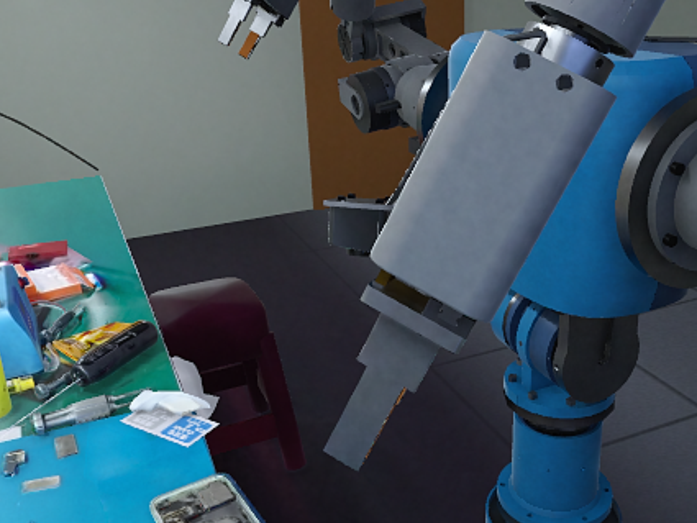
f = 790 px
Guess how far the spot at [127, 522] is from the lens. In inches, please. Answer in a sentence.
The camera is separated from the spot at [127, 522] by 26.8 inches.
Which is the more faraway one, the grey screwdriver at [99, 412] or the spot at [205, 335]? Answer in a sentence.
Ranking the grey screwdriver at [99, 412] and the spot at [205, 335] by depth, the farther comes out as the spot at [205, 335].
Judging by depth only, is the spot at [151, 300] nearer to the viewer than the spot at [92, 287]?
No
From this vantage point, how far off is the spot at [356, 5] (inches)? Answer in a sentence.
Measured from the camera, the spot at [356, 5] is 47.4 inches away.
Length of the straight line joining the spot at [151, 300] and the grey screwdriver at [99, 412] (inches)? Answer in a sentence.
The segment joining the spot at [151, 300] and the grey screwdriver at [99, 412] has a length of 49.6 inches.
